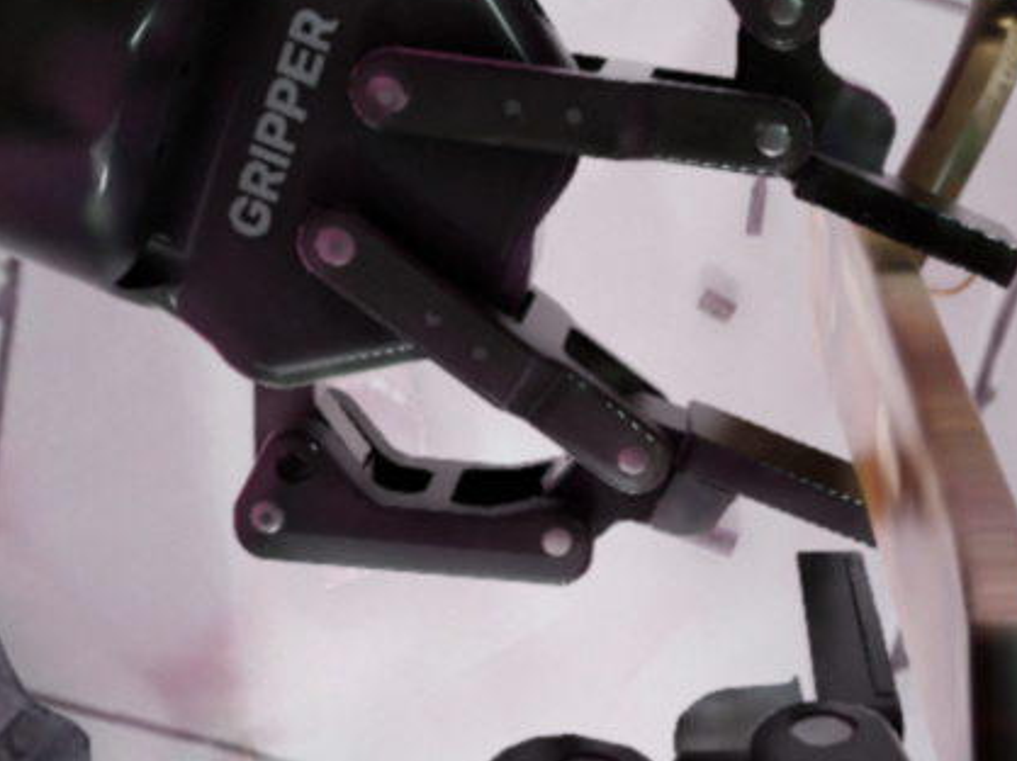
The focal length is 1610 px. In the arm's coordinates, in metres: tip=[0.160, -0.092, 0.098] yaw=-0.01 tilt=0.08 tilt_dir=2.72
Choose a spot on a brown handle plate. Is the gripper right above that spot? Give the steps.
Brown handle plate: at (889, 358)
Spot straight below the gripper: (957, 499)
Error right in the picture: about -0.008 m
Error up in the picture: about 0.016 m
Picture right, in the arm's axes = (cos(yaw), sin(yaw)) = (cos(-0.01), sin(-0.01)) = (1.000, -0.010)
Picture up, in the arm's axes = (-sin(yaw), cos(yaw)) = (0.010, 1.000)
Move = error right * picture right + error up * picture up = -0.008 * (1.000, -0.010) + 0.016 * (0.010, 1.000) = (-0.008, 0.016) m
Goal = tip + move = (0.160, -0.092) + (-0.008, 0.016) = (0.152, -0.076) m
Distance to move = sqrt((-0.008)^2 + 0.016^2) = 0.018 m
Lined up (within 0.02 m)? 0.018 < 0.02, so yes
